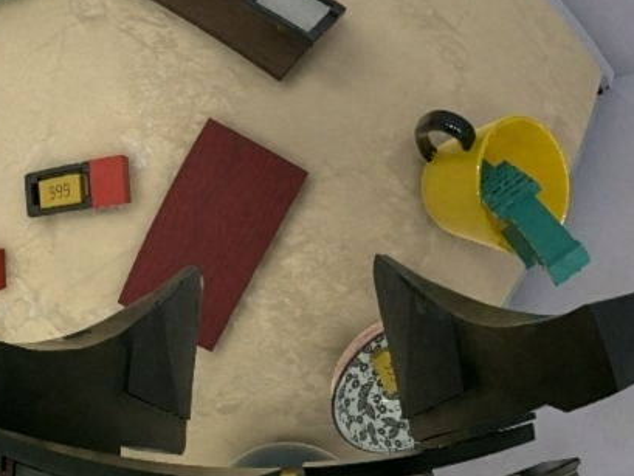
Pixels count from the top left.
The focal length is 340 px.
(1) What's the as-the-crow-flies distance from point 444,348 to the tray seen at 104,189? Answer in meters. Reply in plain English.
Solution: Just about 0.238 m.
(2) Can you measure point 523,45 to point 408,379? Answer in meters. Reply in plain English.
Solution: Somewhere around 0.362 m.
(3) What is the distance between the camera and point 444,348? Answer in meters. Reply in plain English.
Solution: The camera is 0.079 m from point 444,348.
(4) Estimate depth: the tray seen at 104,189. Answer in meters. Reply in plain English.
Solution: I'd estimate 0.215 m.
